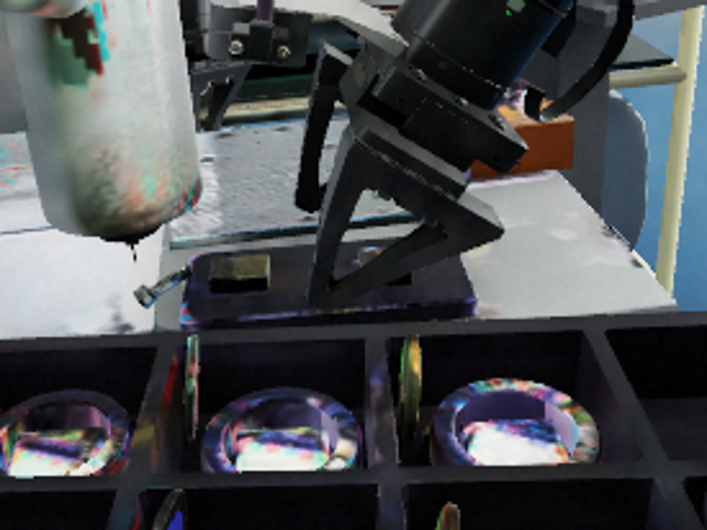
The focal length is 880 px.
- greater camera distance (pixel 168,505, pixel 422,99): pixel 422,99
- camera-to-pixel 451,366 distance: 0.298 meters
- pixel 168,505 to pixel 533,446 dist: 0.111 meters
